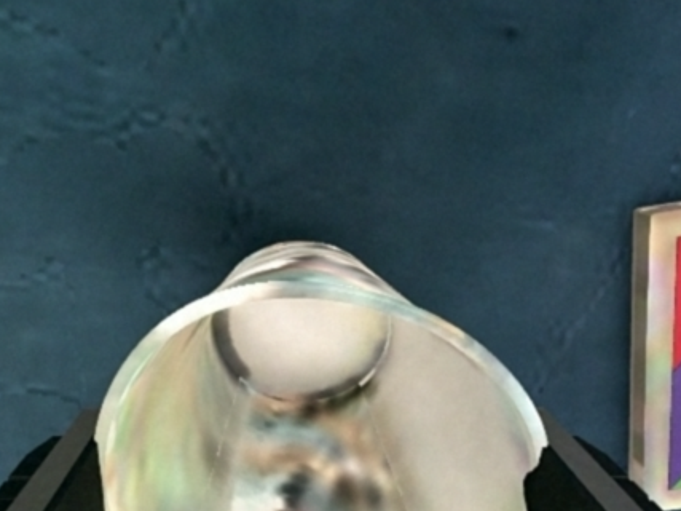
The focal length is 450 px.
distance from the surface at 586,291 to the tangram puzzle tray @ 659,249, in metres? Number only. 0.026
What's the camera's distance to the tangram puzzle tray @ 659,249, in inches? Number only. 6.6
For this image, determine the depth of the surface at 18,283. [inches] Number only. 5.9
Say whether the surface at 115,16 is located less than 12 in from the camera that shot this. Yes
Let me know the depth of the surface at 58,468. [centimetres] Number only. 6.5
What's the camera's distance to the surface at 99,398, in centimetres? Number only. 16.4
